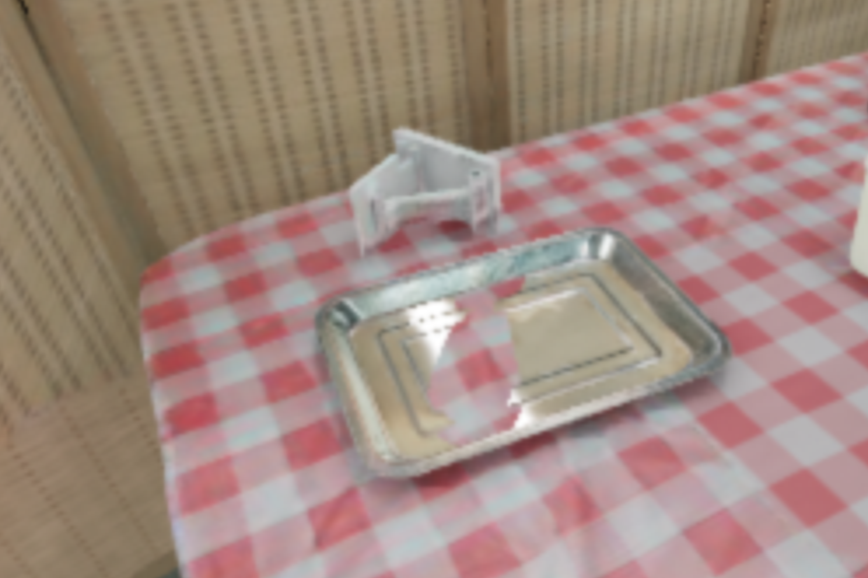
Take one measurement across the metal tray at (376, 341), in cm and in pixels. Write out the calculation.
True span ≈ 25.0 cm
Opposite edges: (339, 397), (675, 285)
Span in the image = √((675 - 339)² + (397 - 285)²) = 354 px
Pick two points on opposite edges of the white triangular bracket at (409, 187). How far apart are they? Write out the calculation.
True span ≈ 12.0 cm
Opposite edges: (350, 199), (500, 171)
Span in the image = √((500 - 350)² + (199 - 171)²) = 153 px
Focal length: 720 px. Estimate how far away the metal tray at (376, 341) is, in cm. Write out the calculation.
Depth = focal length × true span / span in the image = 720 × 25.0 / 354 = 50.8 cm
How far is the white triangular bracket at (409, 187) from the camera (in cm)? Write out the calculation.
Depth = focal length × true span / span in the image = 720 × 12.0 / 153 = 56.5 cm
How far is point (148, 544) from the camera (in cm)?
110.6
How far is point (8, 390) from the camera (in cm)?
86.3
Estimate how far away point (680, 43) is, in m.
1.090
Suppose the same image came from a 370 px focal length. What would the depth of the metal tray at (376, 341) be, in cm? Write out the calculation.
Depth = focal length × true span / span in the image = 370 × 25.0 / 354 = 26.1 cm
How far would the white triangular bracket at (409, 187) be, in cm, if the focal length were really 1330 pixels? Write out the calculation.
Depth = focal length × true span / span in the image = 1330 × 12.0 / 153 = 104.3 cm
